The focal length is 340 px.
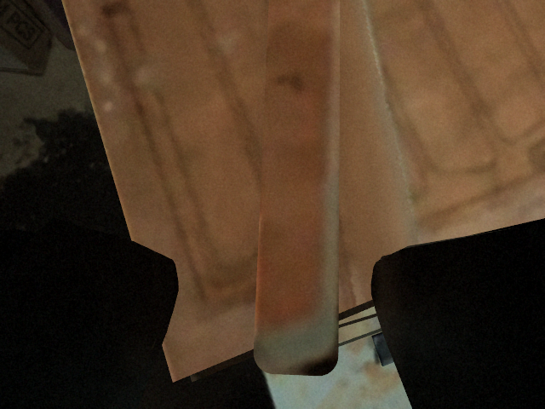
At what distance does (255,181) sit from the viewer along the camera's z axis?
0.108 meters

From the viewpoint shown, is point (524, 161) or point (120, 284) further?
point (524, 161)

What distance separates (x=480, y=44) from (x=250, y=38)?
0.252 feet

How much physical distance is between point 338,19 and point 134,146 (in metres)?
0.073

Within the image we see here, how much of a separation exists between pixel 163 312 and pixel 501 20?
140mm

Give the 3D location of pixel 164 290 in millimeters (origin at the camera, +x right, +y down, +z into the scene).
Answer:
(-27, 22, 88)

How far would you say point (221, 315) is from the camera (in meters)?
0.101

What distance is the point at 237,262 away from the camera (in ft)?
0.341

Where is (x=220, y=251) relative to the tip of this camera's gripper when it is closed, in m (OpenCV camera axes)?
(-0.015, 0.001, 0.011)

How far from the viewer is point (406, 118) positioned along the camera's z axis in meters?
0.111

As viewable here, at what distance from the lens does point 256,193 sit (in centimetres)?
10.7

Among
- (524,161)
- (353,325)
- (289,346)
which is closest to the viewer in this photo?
(289,346)

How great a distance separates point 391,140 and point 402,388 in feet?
0.624

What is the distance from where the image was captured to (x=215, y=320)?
10.1 centimetres

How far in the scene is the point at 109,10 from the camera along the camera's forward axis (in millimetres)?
119

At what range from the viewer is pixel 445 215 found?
105 mm

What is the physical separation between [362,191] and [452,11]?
71mm

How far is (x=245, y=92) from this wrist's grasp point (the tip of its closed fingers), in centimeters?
5.4

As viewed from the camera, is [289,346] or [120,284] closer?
[120,284]

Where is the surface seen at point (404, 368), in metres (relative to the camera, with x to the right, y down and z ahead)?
(0.028, 0.035, 0.074)

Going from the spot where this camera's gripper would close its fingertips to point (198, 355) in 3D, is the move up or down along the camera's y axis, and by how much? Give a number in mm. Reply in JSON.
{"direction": "down", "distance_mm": 30}

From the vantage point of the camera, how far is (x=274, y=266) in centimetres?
8.9

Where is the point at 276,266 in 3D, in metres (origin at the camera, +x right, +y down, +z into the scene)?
(0.001, 0.016, 0.089)

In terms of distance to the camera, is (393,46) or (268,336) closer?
(268,336)

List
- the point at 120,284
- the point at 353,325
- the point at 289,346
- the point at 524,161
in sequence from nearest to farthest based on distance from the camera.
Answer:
the point at 120,284
the point at 289,346
the point at 524,161
the point at 353,325

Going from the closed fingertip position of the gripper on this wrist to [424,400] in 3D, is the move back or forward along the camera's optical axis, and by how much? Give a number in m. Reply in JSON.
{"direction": "back", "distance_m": 0.028}
